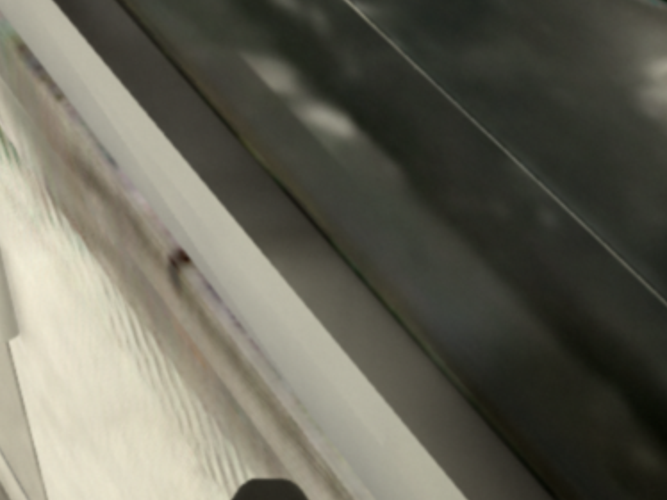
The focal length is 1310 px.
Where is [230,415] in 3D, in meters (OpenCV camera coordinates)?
(-0.037, 0.060, 0.478)

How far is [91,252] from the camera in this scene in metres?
0.553

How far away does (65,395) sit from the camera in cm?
76.0

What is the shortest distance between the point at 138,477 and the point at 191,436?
0.147 meters

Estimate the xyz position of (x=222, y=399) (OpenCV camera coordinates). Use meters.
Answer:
(-0.041, 0.054, 0.479)

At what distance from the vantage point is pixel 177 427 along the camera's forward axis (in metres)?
0.557

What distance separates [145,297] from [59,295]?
6.08 inches

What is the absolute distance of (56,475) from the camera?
0.934 m

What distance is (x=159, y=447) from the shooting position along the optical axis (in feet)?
1.978

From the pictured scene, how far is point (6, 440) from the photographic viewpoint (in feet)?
3.611

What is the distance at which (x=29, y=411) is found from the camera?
2.994 feet

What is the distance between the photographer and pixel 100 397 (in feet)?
2.203

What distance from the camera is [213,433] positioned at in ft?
1.674

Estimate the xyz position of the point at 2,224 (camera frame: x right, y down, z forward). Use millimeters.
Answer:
(-179, -14, 700)

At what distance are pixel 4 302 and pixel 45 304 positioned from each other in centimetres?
9.0

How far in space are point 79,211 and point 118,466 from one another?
0.712ft

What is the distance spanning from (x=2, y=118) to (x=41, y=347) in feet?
0.676
